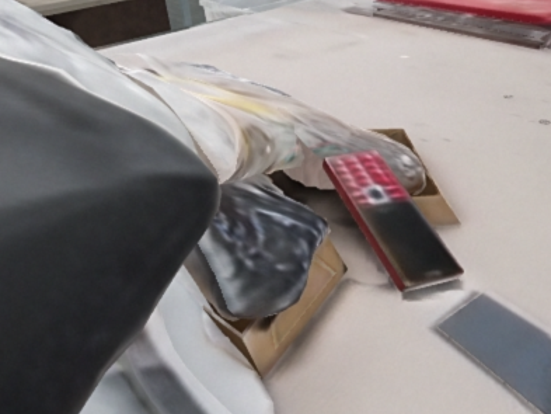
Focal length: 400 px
As the crow flies, the red black rectangular block at (389, 230) to the spot at pixel (484, 212) is 13 cm.
The spot at pixel (20, 382) appears at a camera distance of 11 cm.
In camera coordinates, the red black rectangular block at (389, 230) has a depth of 35 cm.
Of the spot at pixel (532, 128) and the spot at pixel (484, 212), the more distant from the viewpoint is the spot at pixel (532, 128).
From where the picture was taken, the spot at pixel (398, 54) is about 79 cm away.
The spot at pixel (439, 97) lies at roughly 62 cm from the camera.
The spot at pixel (136, 354) and the spot at pixel (254, 10) differ in depth, and the closer of them is the spot at pixel (136, 354).
The 3D distance between the spot at pixel (20, 382) and the spot at pixel (254, 10) comes to 203 cm.
